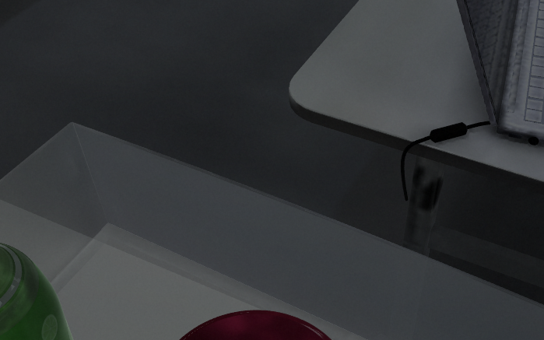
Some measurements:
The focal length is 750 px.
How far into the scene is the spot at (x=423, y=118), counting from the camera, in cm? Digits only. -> 73.3
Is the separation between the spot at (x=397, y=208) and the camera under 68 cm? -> no
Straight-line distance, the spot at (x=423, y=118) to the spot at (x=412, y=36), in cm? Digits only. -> 14.5
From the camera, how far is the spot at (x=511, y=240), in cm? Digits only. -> 150.3
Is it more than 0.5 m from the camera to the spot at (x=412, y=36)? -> yes
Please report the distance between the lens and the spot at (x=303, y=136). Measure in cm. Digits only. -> 174.6
